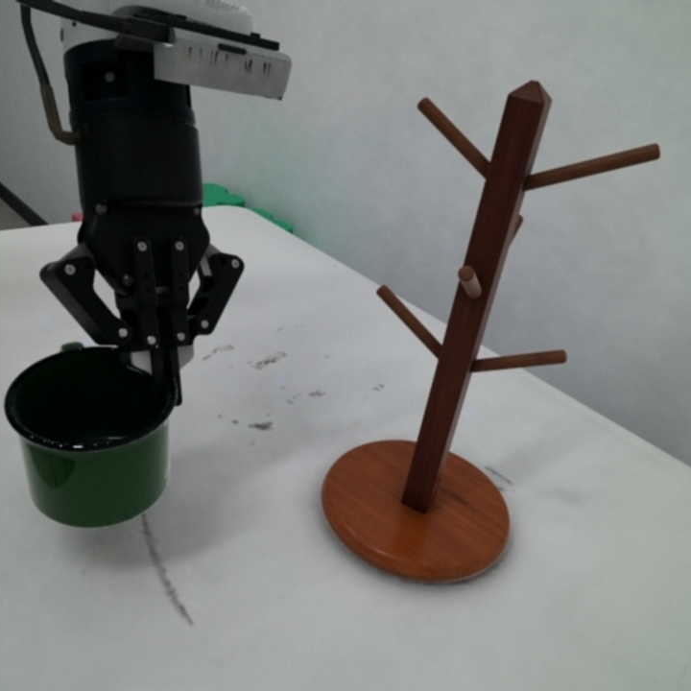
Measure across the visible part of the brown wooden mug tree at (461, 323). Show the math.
True span ≈ 32.3 cm
Endpoints: (367, 564), (551, 97)
Span in pixels = √((551 - 367)² + (564 - 97)²) = 502 px
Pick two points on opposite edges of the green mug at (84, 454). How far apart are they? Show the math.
True span ≈ 11.4 cm
Endpoints: (78, 527), (95, 346)
Span in pixels = √((95 - 78)² + (527 - 346)²) = 182 px
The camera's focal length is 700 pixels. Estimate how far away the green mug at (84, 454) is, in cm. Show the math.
Distance = focal length · true span / span in pixels = 700 · 11.4 / 182 = 43.8 cm
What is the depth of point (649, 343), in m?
0.851
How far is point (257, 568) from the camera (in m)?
0.482
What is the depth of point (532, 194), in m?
0.924
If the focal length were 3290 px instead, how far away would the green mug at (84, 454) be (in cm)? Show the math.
Distance = focal length · true span / span in pixels = 3290 · 11.4 / 182 = 206.1 cm
